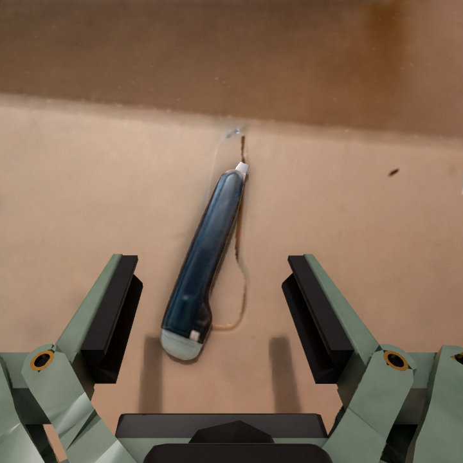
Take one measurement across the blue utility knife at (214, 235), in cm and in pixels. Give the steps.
Actual span ≈ 14.8 cm
Endpoints: (175, 356), (239, 163)
Apparent span = √((239 − 175)² + (356 − 163)²) = 203 px
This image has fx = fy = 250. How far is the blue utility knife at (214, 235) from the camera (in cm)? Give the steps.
Depth = focal length × actual span ÷ apparent span = 250 × 14.8 ÷ 203 = 18.2 cm
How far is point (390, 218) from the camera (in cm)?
19.8
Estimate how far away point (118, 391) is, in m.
0.177
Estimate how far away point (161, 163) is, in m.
0.205
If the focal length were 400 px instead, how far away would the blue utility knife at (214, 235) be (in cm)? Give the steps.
Depth = focal length × actual span ÷ apparent span = 400 × 14.8 ÷ 203 = 29.2 cm
